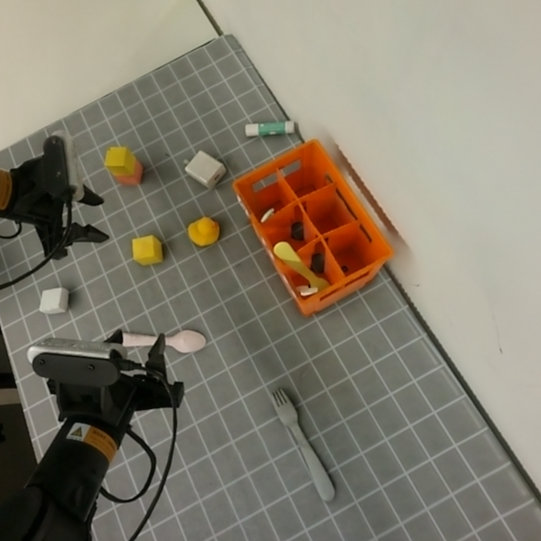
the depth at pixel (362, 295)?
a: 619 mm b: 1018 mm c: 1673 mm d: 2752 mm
a

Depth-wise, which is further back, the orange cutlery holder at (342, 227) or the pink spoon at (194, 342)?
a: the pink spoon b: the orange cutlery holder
a

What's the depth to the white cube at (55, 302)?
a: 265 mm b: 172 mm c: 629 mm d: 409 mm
c

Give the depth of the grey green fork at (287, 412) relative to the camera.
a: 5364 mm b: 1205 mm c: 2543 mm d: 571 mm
d

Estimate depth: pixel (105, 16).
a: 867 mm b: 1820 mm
a

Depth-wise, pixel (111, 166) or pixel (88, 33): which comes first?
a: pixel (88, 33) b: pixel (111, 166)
b

